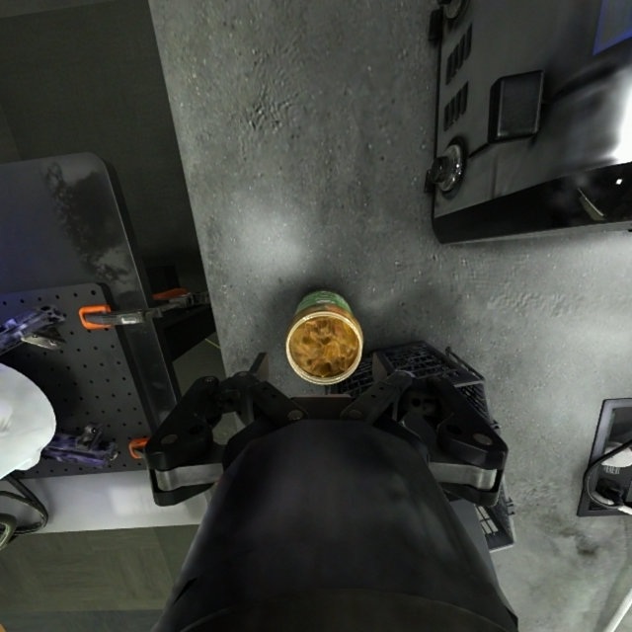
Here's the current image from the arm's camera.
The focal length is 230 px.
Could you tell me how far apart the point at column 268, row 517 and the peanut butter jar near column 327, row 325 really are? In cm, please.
17.4 centimeters.
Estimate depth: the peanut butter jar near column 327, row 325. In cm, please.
21.4 centimeters.
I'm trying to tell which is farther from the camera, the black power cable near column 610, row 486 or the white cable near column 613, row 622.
The white cable.
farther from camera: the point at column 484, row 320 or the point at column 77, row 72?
The point at column 77, row 72.
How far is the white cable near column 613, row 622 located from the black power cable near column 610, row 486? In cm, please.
32.5 centimeters.
